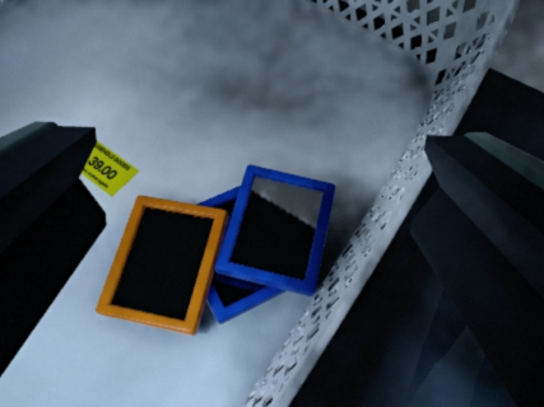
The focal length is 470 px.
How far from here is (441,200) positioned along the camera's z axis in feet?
0.31

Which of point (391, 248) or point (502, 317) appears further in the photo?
point (391, 248)

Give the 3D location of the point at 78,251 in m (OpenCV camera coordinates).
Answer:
(-0.035, 0.009, 0.084)

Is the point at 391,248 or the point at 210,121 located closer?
the point at 391,248

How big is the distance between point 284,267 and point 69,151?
12.6 cm

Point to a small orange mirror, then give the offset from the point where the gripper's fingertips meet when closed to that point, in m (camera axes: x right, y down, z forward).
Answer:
(176, 234), offset (-0.037, 0.021, 0.094)

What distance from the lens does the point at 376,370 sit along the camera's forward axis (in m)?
0.19

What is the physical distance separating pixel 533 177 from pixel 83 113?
0.720 feet

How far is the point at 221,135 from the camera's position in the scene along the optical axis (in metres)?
0.24

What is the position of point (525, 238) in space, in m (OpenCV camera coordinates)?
(0.030, 0.004, 0.057)

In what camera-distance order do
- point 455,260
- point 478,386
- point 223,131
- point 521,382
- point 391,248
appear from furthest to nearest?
point 223,131, point 391,248, point 478,386, point 455,260, point 521,382

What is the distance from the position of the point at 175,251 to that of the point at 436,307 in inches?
4.50

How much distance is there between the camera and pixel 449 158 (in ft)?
0.27

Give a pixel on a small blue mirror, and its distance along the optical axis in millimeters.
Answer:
[289,248], 197 millimeters

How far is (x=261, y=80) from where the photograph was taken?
0.843ft

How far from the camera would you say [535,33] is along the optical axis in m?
0.28

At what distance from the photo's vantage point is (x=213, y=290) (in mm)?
190

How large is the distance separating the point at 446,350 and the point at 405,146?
99 mm

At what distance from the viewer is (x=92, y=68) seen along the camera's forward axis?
0.25 metres
